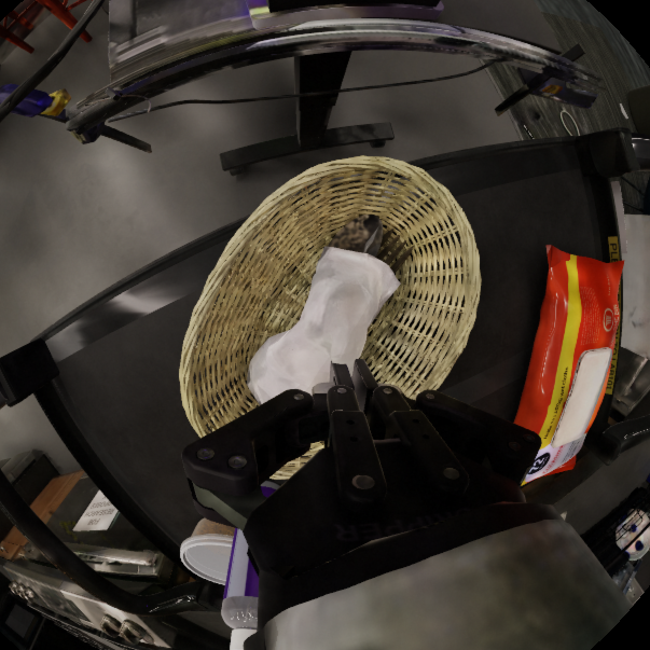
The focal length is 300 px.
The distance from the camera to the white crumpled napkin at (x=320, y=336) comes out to 161 mm.
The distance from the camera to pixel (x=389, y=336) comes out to 225 mm.
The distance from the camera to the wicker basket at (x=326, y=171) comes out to 152 mm.
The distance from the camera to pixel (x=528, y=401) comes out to 239 mm.
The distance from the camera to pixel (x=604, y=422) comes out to 291 mm.
